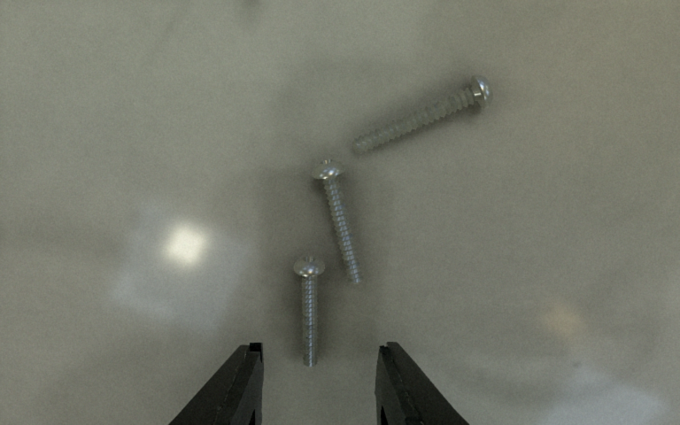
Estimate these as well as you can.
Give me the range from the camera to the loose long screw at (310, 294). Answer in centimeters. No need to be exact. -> 11 cm
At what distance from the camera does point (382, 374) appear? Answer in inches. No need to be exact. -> 3 in
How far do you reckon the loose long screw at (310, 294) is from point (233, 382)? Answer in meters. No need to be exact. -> 0.03 m
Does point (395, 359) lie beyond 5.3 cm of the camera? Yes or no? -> Yes
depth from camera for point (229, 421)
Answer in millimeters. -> 64 mm
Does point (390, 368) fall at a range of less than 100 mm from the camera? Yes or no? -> Yes
